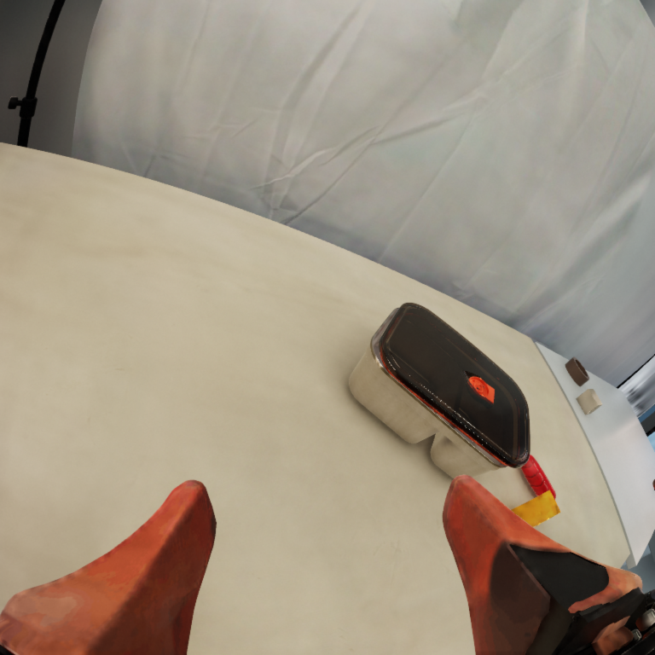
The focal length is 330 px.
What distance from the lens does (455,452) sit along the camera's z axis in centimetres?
30.9

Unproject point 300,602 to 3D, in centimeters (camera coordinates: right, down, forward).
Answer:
(-1.9, 19.9, 17.8)

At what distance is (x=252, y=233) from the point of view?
0.485m

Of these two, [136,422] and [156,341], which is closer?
[136,422]

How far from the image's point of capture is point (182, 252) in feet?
1.232

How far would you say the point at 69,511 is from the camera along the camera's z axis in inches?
5.69

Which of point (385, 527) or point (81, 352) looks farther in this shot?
point (385, 527)

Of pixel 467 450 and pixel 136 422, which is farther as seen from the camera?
pixel 467 450

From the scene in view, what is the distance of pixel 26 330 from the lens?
20.1 cm

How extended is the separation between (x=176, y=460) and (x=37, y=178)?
465 mm

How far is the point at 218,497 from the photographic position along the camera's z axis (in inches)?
8.31

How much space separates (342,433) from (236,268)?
9.59 inches

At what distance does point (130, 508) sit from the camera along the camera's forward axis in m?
0.171

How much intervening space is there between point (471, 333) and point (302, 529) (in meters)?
0.551

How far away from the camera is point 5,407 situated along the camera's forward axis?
6.14 inches

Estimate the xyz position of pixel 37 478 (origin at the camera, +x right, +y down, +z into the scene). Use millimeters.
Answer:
(-197, 103, 143)

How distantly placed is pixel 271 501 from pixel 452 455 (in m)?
0.195
